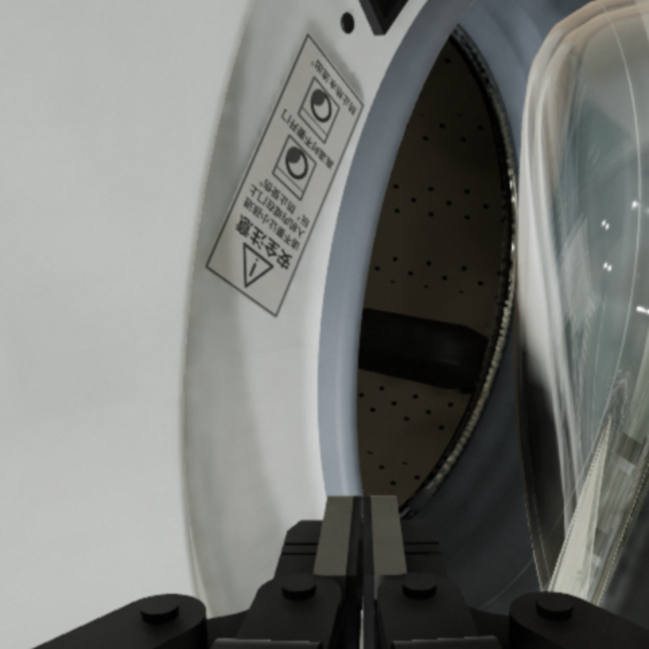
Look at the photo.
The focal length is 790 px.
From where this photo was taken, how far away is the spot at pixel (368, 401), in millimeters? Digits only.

714

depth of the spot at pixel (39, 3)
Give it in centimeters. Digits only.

15.4

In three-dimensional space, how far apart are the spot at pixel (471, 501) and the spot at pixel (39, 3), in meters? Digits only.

0.419

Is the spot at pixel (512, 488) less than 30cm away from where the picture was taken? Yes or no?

No.

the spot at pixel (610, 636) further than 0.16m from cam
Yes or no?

No.

